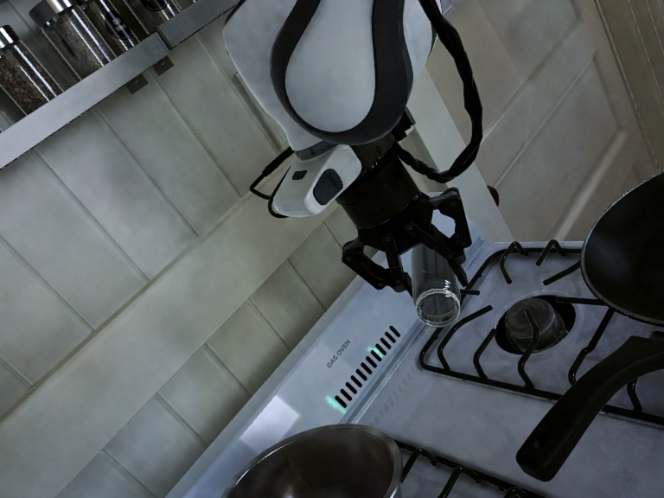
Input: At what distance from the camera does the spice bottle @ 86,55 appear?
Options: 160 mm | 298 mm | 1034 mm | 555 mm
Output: 555 mm
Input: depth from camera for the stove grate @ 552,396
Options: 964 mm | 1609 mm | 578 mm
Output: 578 mm
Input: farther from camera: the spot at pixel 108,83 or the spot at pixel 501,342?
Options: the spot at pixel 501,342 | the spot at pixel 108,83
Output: the spot at pixel 501,342
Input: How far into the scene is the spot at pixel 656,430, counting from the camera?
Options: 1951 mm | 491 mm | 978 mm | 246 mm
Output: 491 mm
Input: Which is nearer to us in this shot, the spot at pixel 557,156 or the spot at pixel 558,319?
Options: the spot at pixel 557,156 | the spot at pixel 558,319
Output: the spot at pixel 558,319
